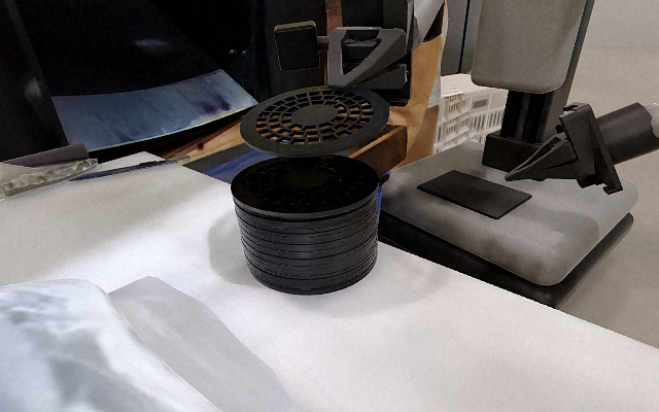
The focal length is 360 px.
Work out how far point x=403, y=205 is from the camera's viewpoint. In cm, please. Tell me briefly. About 84.8 centimetres.
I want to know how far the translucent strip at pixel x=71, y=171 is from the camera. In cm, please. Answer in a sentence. It's roughly 41.9 centimetres from the lens.
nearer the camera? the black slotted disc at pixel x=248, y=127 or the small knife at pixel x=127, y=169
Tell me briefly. The black slotted disc, it seems.
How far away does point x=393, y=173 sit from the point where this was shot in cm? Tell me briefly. 93.1 centimetres from the camera.
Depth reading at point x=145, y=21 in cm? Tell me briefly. 97.2 centimetres, roughly.
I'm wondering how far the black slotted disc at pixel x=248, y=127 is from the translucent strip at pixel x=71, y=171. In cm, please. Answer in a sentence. The distance is about 30.2 centimetres.
